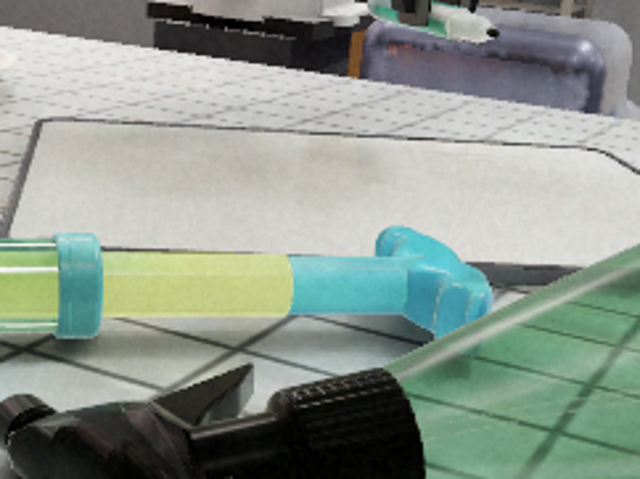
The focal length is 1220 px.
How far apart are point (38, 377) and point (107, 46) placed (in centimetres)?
63.7

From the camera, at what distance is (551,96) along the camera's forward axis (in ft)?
3.286

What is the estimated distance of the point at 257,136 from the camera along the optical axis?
0.614 m

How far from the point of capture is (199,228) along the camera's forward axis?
443mm

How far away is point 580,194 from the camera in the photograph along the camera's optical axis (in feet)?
1.810

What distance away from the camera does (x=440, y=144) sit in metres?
0.635

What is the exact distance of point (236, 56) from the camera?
1.105 metres

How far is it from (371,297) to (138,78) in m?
0.468

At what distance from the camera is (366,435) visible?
9.22 inches

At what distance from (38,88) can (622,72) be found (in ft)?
1.919

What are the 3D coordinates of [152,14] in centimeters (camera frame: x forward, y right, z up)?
(114.2, -15.7, 20.9)

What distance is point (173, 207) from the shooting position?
46.8cm

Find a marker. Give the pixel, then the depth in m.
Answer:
(440, 19), 0.581 m

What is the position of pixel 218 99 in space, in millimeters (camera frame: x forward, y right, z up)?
(745, -62, 85)
